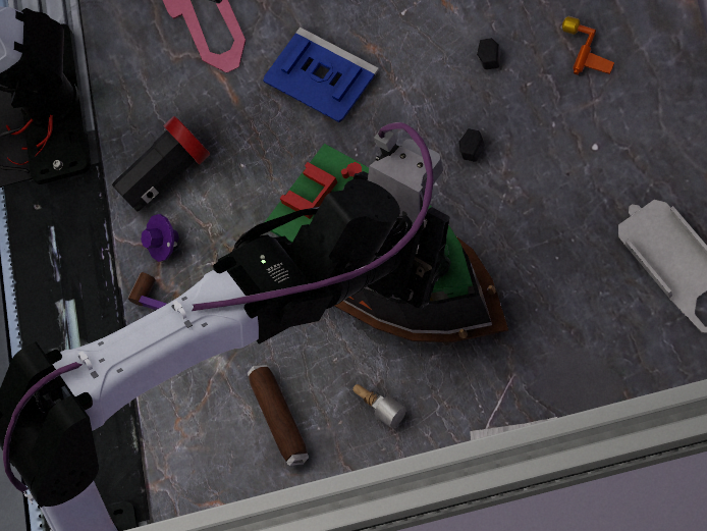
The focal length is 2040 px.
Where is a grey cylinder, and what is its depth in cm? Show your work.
Location: (394, 414)
Edges: (354, 386), (401, 419)
Apparent span = √((401 - 354)² + (419 - 386)²) = 57 px
Actual span ≈ 6.3 cm
Depth = focal length × actual span / apparent span = 2040 × 6.3 / 57 = 225.5 cm
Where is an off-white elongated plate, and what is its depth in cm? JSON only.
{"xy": [683, 251], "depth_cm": 218.1}
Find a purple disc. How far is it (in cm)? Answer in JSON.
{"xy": [154, 236], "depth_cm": 227.7}
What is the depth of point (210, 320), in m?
1.807
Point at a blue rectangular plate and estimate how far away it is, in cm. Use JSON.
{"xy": [304, 48], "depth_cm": 234.5}
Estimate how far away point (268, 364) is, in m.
2.235
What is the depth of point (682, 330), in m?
2.153
